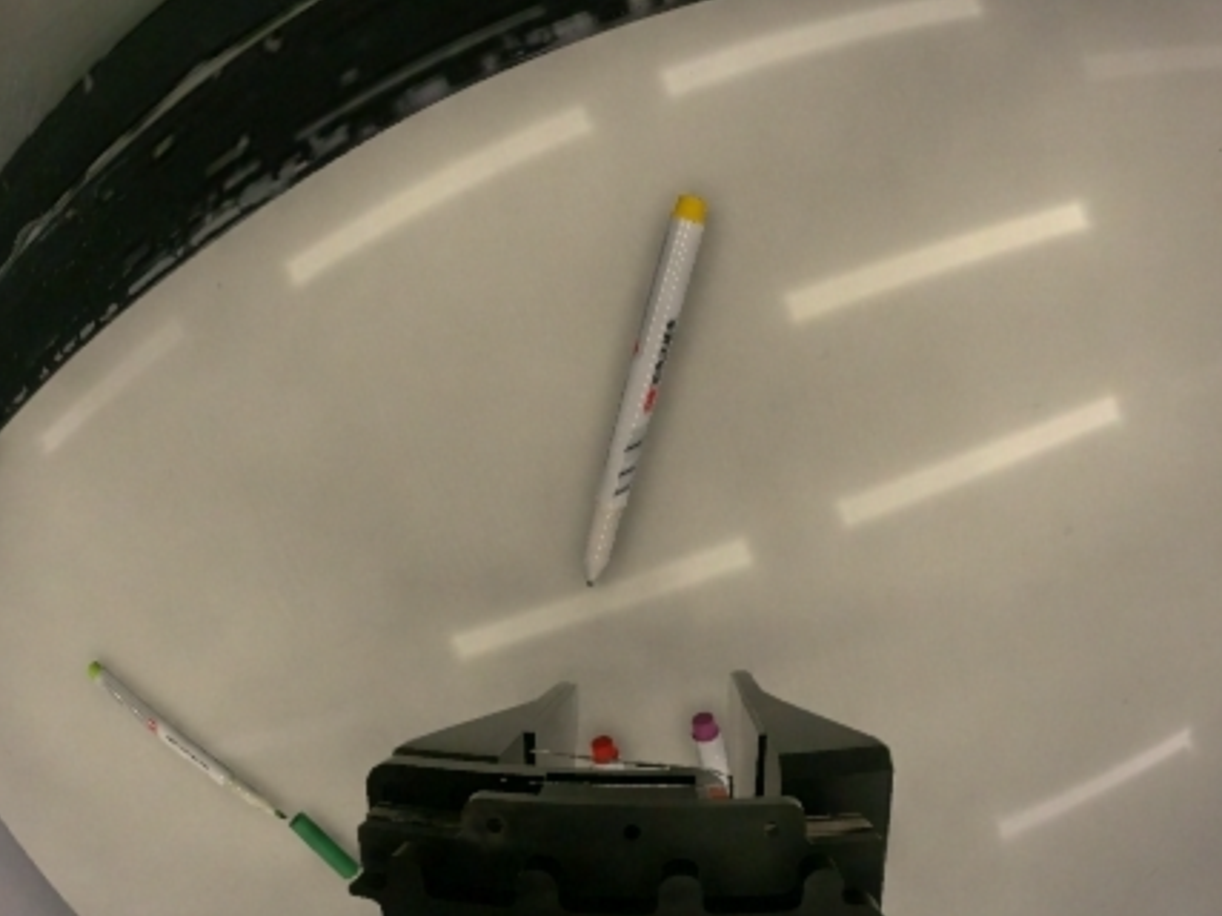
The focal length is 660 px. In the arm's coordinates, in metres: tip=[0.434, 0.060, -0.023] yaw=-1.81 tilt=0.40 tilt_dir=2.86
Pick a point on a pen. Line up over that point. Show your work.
Pen: at (605, 522)
Spot straight below the gripper: (657, 638)
Gap right in the image: about -0.017 m
Gap up in the image: about 0.047 m
Image right, in the arm's axes = (cos(yaw), sin(yaw)) = (cos(-1.81), sin(-1.81)) = (-0.237, -0.972)
Image up, in the arm's axes = (-sin(yaw), cos(yaw)) = (0.972, -0.237)
Move = gap right * image right + gap up * image up = -0.017 * (-0.237, -0.972) + 0.047 * (0.972, -0.237) = (0.050, 0.005) m
Goal = tip + move = (0.434, 0.060) + (0.050, 0.005) = (0.484, 0.065) m
Distance to move = sqrt(0.050^2 + 0.005^2) = 0.050 m
Already lined up (within 0.02 m)? 0.050 >= 0.02, so no
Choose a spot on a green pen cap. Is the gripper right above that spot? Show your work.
Green pen cap: at (324, 851)
Spot straight below the gripper: (657, 638)
Gap right in the image: about -0.168 m
Gap up in the image: about -0.127 m
Image right, in the arm's axes = (cos(yaw), sin(yaw)) = (cos(-1.81), sin(-1.81)) = (-0.237, -0.972)
Image up, in the arm's axes = (-sin(yaw), cos(yaw)) = (0.972, -0.237)
Move = gap right * image right + gap up * image up = -0.168 * (-0.237, -0.972) + (-0.127) * (0.972, -0.237) = (-0.084, 0.193) m
Goal = tip + move = (0.434, 0.060) + (-0.084, 0.193) = (0.350, 0.253) m
Distance to move = sqrt((-0.084)^2 + 0.193^2) = 0.210 m
Lined up (within 0.02 m)? 0.210 >= 0.02, so no
